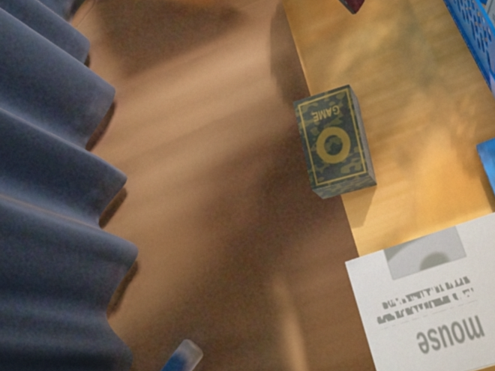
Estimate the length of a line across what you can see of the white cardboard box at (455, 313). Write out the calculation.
Actual size ~ 11.1 cm
Edge pixels: (429, 233), (474, 370)
Size in pixels = sqrt((474 - 429)**2 + (370 - 233)**2) = 144 px
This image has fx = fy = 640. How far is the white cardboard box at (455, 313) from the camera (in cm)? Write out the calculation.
Distance = focal length * actual size / size in pixels = 640 * 11.1 / 144 = 49.3 cm
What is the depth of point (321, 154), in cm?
63.0
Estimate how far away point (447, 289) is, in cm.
52.1
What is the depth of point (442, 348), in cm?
50.7
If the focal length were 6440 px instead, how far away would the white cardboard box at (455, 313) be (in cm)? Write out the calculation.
Distance = focal length * actual size / size in pixels = 6440 * 11.1 / 144 = 496.4 cm
